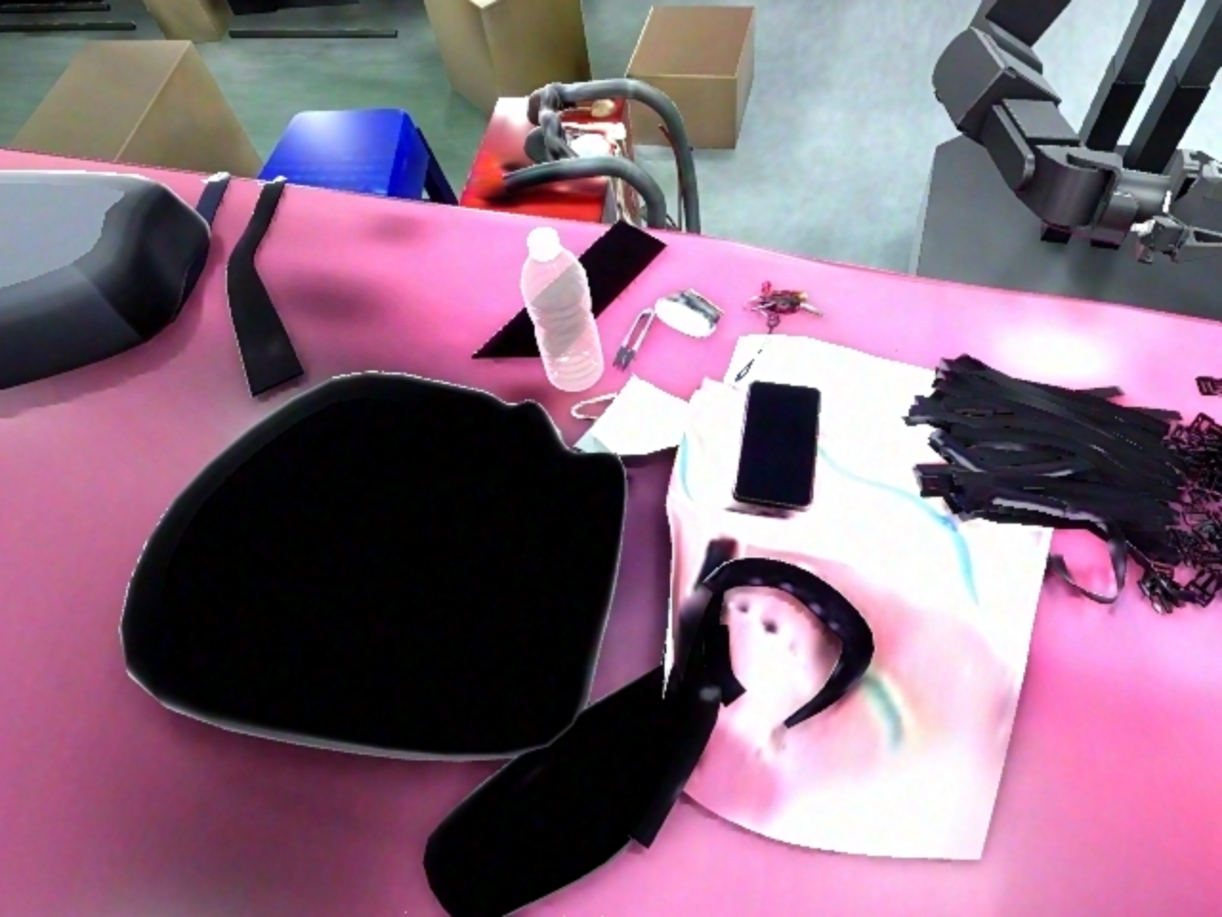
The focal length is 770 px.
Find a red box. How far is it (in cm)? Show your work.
Location: (537, 161)
Opposite edges: (483, 136), (692, 160)
Apparent size = sqrt((692 - 483)^2 + (160 - 136)^2) = 210 px
Actual size: about 40.6 cm
Distance from the camera = focal length * actual size / apparent size = 770 * 40.6 / 210 = 148.9 cm
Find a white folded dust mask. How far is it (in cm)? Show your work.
Location: (648, 423)
Opposite edges: (580, 418), (685, 412)
Apparent size = sqrt((685 - 580)^2 + (418 - 412)^2) = 105 px
Actual size: about 12.1 cm
Distance from the camera = focal length * actual size / apparent size = 770 * 12.1 / 105 = 88.7 cm
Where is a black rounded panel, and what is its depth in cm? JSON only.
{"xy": [287, 625], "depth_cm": 71.5}
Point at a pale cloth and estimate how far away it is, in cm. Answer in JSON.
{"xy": [955, 717], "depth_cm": 66.5}
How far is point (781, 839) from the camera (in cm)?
63.7
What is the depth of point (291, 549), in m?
0.76
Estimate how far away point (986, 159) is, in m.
1.75
